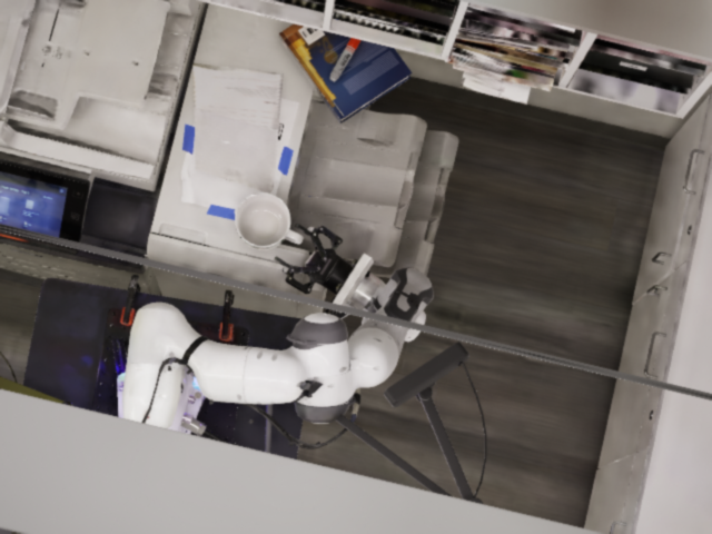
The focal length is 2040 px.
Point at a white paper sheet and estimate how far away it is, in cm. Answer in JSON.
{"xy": [199, 183], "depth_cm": 448.5}
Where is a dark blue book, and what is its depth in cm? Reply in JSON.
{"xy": [350, 92], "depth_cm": 448.7}
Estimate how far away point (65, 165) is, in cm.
447.6
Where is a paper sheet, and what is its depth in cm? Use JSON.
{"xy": [253, 115], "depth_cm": 451.4}
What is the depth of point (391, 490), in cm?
310.7
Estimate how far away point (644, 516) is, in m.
4.544
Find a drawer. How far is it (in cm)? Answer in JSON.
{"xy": [660, 372], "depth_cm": 470.6}
